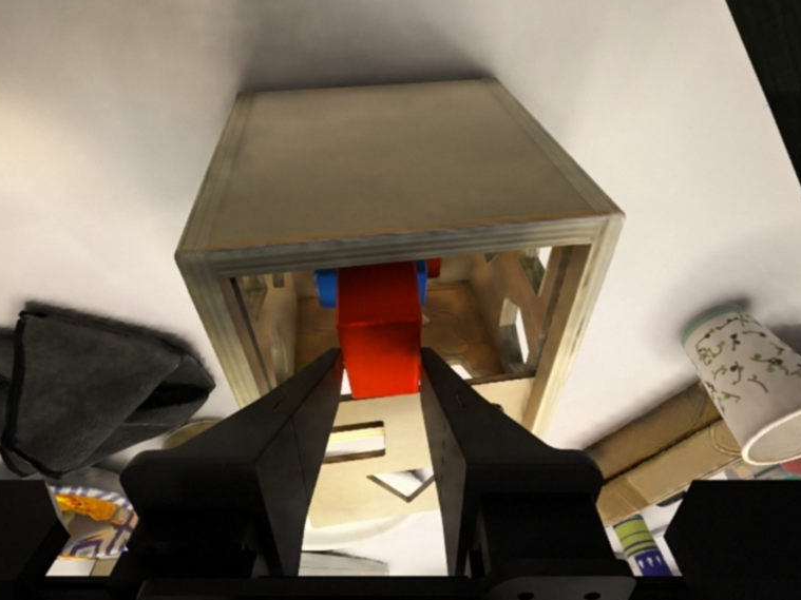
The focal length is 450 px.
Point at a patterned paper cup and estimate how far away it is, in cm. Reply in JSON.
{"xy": [797, 408], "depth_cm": 32.0}
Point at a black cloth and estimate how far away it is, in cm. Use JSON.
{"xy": [56, 385], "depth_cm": 31.4}
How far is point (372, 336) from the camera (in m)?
0.15
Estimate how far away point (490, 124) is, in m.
0.20
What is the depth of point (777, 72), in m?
1.07
